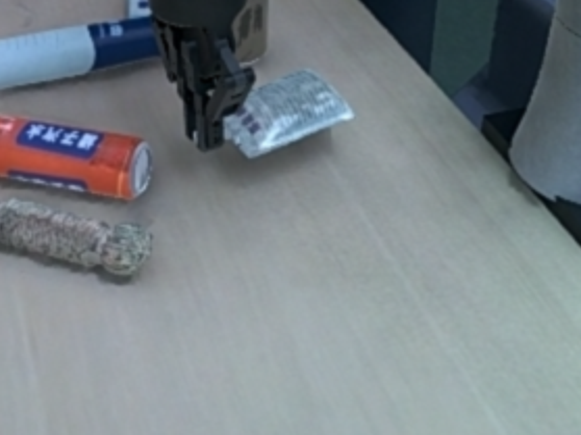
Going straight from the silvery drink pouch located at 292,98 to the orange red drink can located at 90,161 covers 176mm.
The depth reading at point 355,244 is 790mm.
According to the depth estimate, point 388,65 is 998mm from the camera.
